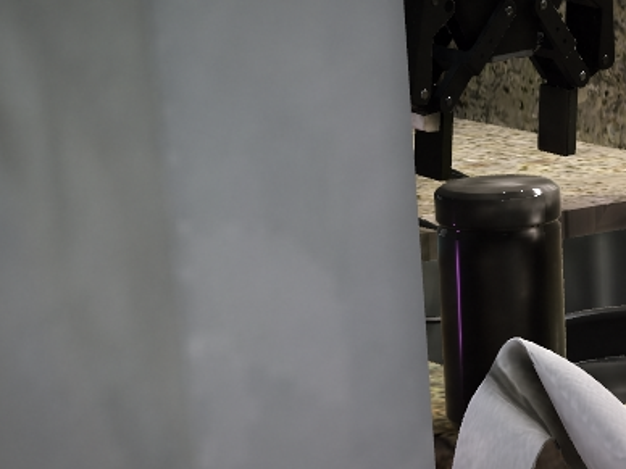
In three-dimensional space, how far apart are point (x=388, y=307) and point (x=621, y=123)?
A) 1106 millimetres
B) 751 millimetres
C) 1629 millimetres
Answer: C
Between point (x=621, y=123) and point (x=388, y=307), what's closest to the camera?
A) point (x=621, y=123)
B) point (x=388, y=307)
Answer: B
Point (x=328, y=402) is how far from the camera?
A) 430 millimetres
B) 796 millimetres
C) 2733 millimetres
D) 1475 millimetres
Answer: B
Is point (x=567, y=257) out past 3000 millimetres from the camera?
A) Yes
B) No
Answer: B
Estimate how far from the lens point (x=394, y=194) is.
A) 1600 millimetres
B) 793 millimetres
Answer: B
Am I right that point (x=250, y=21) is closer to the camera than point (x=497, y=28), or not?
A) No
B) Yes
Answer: B
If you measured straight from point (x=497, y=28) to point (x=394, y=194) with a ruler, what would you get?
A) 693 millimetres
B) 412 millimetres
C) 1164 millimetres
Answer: A
